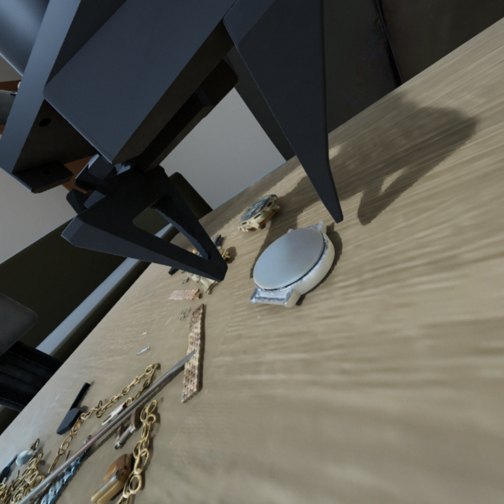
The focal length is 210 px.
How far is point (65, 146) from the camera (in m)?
0.086
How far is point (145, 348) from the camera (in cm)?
17.2
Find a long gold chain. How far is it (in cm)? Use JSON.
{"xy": [52, 466], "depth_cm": 13.0}
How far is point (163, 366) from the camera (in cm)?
13.5
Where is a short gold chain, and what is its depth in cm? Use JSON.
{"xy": [129, 493], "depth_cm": 8.2}
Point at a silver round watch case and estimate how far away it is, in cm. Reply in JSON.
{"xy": [277, 268], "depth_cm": 11.1}
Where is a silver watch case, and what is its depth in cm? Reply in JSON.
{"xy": [285, 297], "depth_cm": 9.6}
